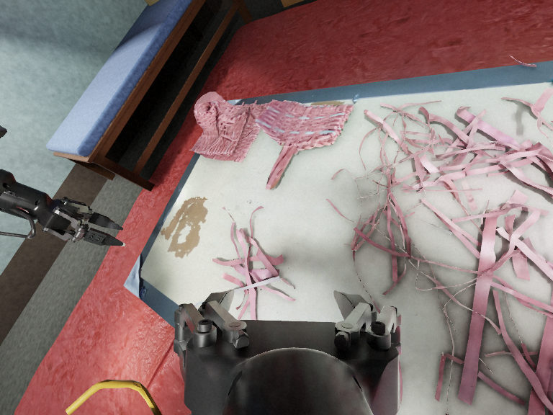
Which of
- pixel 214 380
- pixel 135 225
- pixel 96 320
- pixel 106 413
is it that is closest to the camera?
pixel 214 380

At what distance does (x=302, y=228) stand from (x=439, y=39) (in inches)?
50.51

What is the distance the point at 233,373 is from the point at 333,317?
30.4 cm

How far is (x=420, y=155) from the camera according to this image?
39.3cm

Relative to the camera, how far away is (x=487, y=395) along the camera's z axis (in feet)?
0.830

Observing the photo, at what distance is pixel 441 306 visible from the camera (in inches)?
11.86

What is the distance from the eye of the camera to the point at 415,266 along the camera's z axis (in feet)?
1.089

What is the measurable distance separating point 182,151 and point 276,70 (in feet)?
2.967

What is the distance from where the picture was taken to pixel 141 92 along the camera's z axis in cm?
168.1

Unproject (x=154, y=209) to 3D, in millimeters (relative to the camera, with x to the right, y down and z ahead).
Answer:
(-857, 13, 1716)

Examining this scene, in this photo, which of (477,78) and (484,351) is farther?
(477,78)

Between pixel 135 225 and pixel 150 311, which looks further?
pixel 135 225

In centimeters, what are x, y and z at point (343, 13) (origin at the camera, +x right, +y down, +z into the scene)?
(44.2, -127.4, 160.5)

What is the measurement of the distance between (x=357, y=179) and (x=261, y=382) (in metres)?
0.402

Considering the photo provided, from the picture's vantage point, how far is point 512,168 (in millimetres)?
298

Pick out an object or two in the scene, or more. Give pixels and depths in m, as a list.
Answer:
- pink strip (261, 258): 0.438 m
- pink woven panel (297, 125): 0.533 m

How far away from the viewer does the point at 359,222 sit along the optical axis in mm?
386

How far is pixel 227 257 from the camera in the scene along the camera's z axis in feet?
1.652
